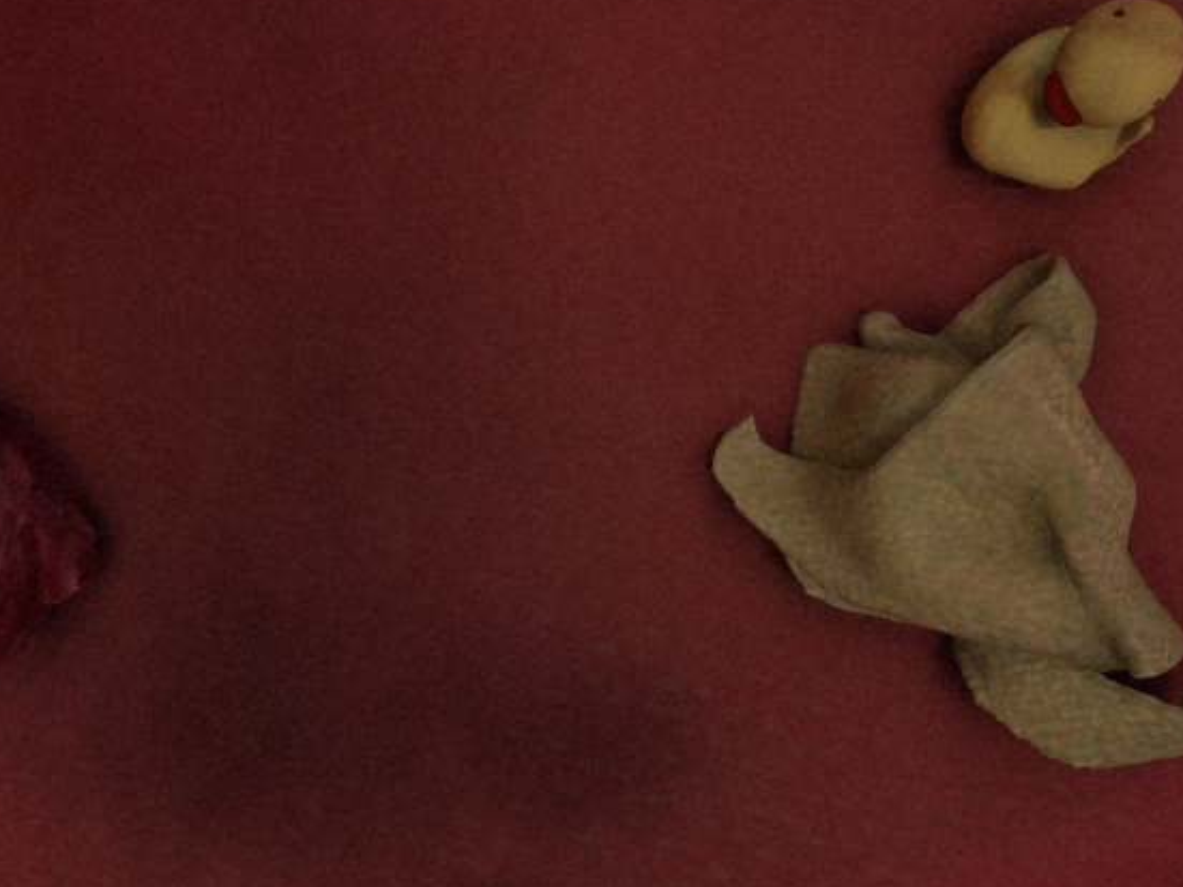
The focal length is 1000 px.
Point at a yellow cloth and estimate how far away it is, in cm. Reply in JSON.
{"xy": [965, 428], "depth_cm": 16.8}
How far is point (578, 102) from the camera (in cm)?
19.2
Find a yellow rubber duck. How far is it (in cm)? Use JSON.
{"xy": [1042, 138], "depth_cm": 17.8}
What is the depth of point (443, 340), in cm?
20.1
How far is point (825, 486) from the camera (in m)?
0.19
